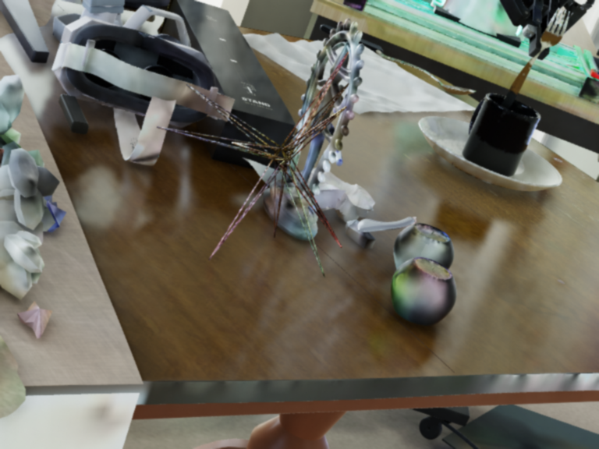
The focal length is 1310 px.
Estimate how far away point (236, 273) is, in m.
1.245
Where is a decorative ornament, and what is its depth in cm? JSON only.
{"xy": [338, 112], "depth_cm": 119.4}
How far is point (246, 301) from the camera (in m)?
1.197
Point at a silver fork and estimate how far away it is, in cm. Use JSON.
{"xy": [516, 86], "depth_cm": 181.3}
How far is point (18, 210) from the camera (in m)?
1.059
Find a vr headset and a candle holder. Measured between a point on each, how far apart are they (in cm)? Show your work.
Vr headset: pixel (87, 45), depth: about 137.4 cm
Candle holder: pixel (420, 305), depth: about 126.3 cm
Difference across the image: about 43.2 cm
Depth difference = 137.4 - 126.3 = 11.1 cm
Total distance = sqrt(difference across the image^2 + depth difference^2) = sqrt(43.2^2 + 11.1^2) = 44.6 cm
